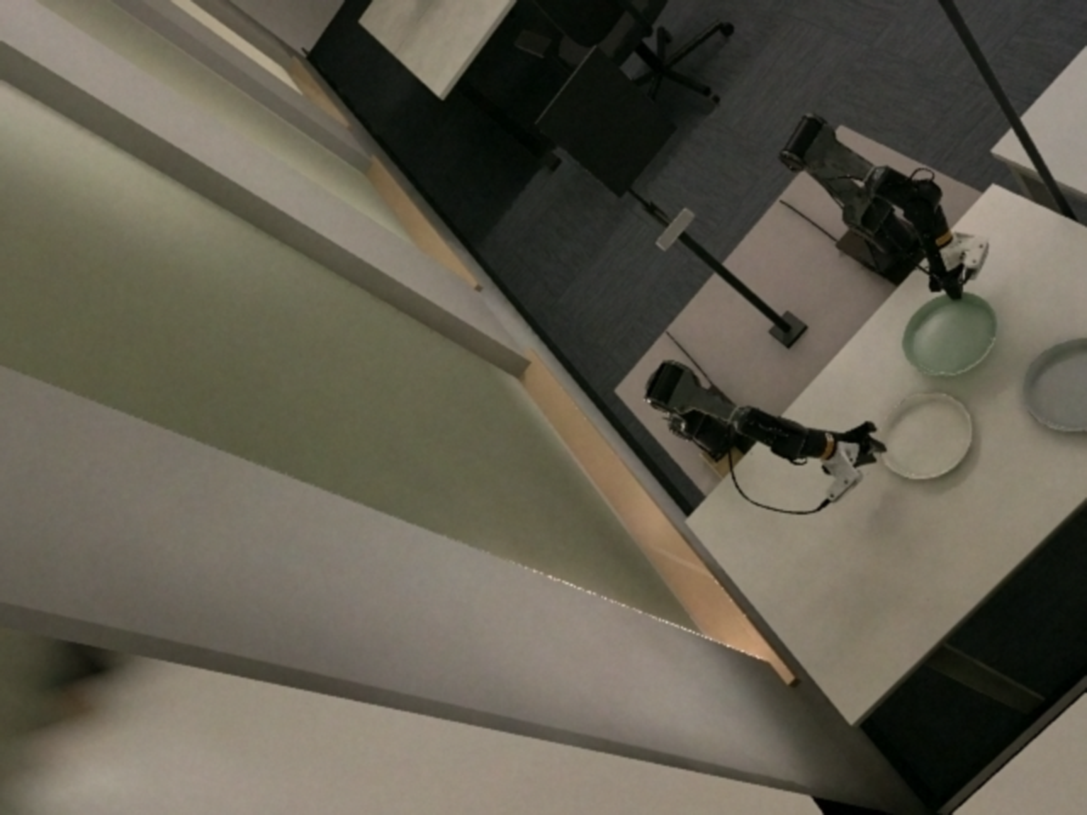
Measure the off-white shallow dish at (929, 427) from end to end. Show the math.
Real size ≈ 17.6 cm
Endpoints: (878, 435), (971, 435)
Apparent size = 971 - 878 = 93 px
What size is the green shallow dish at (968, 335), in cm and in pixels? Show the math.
Real size ≈ 17.4 cm
Endpoints: (903, 333), (994, 333)
Apparent size = 994 - 903 = 91 px
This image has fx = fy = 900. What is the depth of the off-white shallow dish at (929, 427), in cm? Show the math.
Distance = focal length * real size / apparent size = 900 * 17.6 / 93 = 170.3 cm
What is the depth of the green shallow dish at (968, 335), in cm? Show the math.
Distance = focal length * real size / apparent size = 900 * 17.4 / 91 = 172.1 cm
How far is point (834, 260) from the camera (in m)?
2.176
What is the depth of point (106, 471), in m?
1.053
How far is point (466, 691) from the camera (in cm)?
119.1
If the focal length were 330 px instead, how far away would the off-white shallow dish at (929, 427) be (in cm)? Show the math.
Distance = focal length * real size / apparent size = 330 * 17.6 / 93 = 62.5 cm
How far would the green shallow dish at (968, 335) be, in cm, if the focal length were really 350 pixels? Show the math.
Distance = focal length * real size / apparent size = 350 * 17.4 / 91 = 66.9 cm
